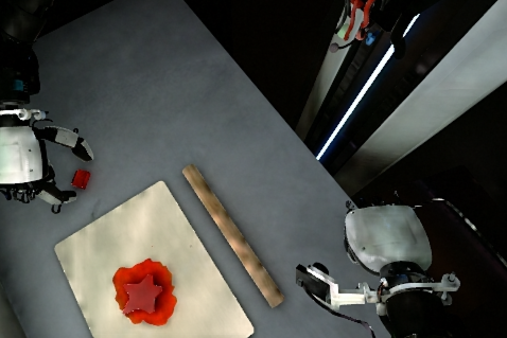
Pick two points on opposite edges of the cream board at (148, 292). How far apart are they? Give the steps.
Real size ≈ 22.5 cm
Edge pixels: (89, 329), (209, 255)
Apparent size = √((209 - 89)² + (329 - 255)²) = 141 px
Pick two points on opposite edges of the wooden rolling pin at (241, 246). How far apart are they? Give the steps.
Real size ≈ 27.6 cm
Edge pixels: (187, 166), (279, 303)
Apparent size = √((279 - 187)² + (303 - 166)²) = 165 px
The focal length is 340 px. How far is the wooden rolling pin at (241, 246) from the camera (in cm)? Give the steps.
Depth = focal length · real size / apparent size = 340 · 27.6 / 165 = 56.9 cm
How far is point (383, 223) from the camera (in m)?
0.441
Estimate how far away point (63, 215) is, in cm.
63.5
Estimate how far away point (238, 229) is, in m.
0.597
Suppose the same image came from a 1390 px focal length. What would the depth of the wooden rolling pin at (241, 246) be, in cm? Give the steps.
Depth = focal length · real size / apparent size = 1390 · 27.6 / 165 = 232.5 cm
